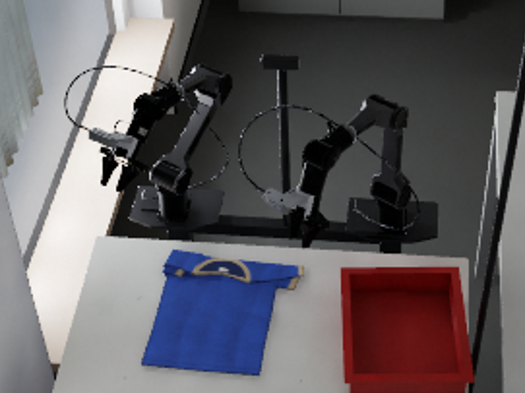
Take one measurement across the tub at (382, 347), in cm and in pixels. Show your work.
Real size ~ 29.2 cm
Edge pixels: (343, 331), (466, 331)
Size in pixels = 466 - 343 = 123 px
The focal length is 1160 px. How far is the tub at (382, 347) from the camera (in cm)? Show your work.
Depth = focal length * real size / size in pixels = 1160 * 29.2 / 123 = 275.4 cm
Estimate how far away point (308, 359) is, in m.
2.80
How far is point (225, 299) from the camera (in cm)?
294.3
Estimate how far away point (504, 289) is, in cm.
292.0
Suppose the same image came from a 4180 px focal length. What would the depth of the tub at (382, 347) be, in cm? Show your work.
Depth = focal length * real size / size in pixels = 4180 * 29.2 / 123 = 992.3 cm
